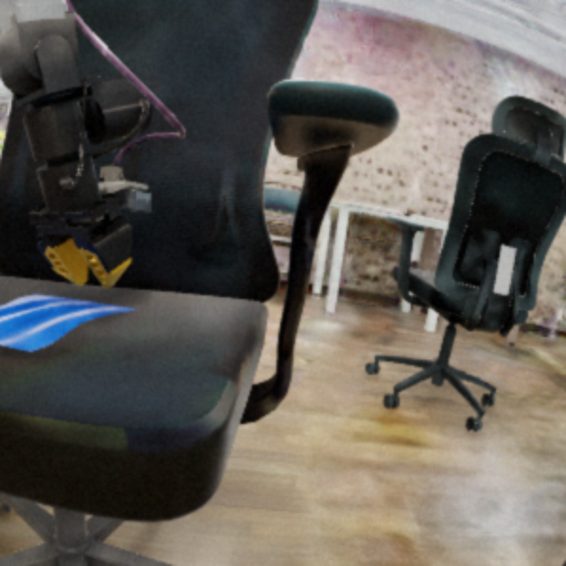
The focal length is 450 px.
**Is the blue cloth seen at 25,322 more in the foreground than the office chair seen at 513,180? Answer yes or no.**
yes

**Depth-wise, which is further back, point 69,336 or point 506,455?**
point 506,455

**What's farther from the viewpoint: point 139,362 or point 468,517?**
point 468,517

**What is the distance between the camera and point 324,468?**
123.2 centimeters

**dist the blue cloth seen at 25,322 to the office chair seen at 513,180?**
154.5 centimeters

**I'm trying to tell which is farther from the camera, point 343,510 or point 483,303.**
point 483,303

